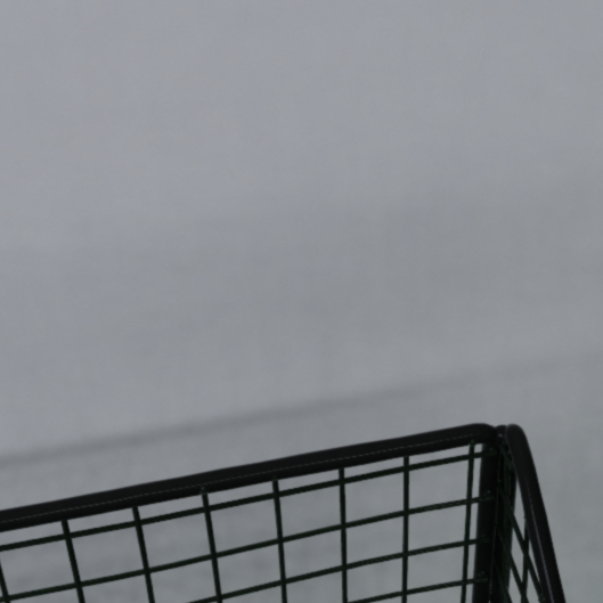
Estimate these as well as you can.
the black wire container near (491,549) z distance from camera (cm)	27.8
sensor-to-point (425,405) distance (cm)	36.5
nearer item, point (106,503) vs point (508,162)	point (106,503)
estimated depth of point (123,420) (cm)	35.0
point (573,14) distance to camera (cm)	29.1
dist the black wire container near (491,549) to point (409,315) (cm)	8.1
